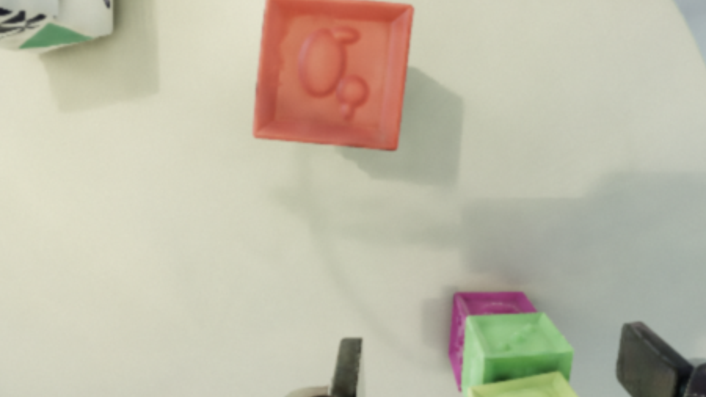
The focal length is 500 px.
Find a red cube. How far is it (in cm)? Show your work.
Location: (312, 79)
Opposite edges: (258, 64), (406, 77)
Span in the image = sqrt((406 - 258)**2 + (77 - 64)**2) = 149 px
Actual span ~ 5.3 cm
Distance from the camera = focal length * actual span / span in the image = 500 * 5.3 / 149 = 17.8 cm
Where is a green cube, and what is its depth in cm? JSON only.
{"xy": [504, 352], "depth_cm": 26.6}
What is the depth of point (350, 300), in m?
0.360
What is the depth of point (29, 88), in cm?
31.6
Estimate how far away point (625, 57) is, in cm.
33.5
